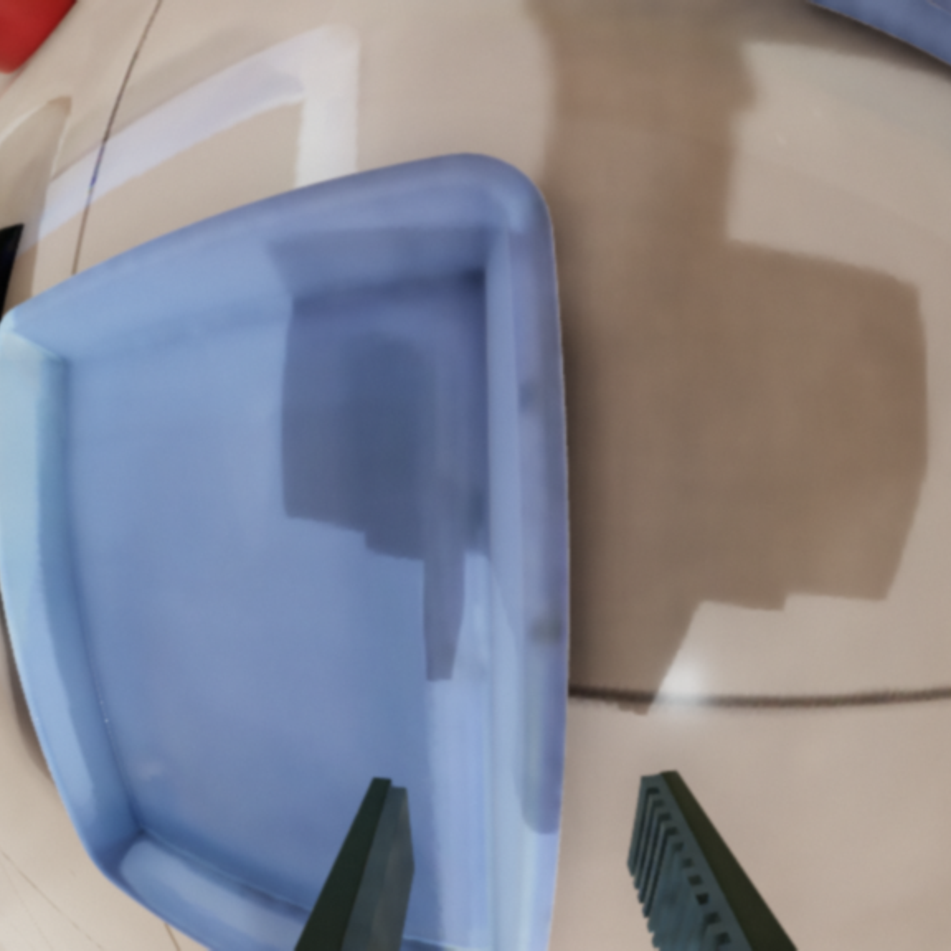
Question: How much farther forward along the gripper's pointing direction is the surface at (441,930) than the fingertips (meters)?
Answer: 0.049 m.

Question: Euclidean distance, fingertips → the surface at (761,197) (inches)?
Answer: 5.9 in.

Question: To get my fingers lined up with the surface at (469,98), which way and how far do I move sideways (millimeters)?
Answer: Left 13 mm.

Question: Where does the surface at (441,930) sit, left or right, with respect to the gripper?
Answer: Left.

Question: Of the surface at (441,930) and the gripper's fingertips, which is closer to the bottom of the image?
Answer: The surface at (441,930).

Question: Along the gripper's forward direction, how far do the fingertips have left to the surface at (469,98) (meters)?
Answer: 0.047 m.

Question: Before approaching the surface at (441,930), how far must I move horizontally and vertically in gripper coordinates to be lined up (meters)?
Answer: Left 0.024 m; down 0.097 m.

